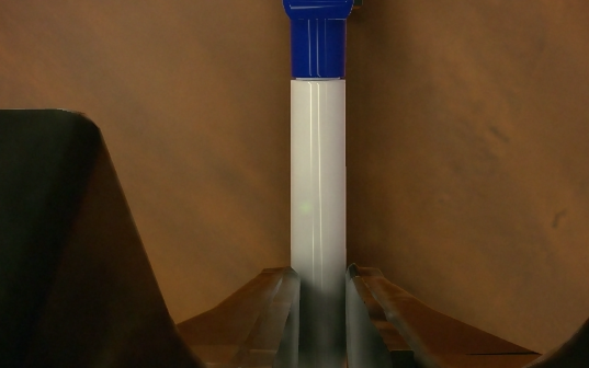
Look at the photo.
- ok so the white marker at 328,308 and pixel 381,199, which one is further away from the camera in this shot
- pixel 381,199
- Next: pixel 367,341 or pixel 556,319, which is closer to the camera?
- pixel 367,341
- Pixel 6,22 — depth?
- about 15.0 centimeters
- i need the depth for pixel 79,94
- about 15.2 centimeters
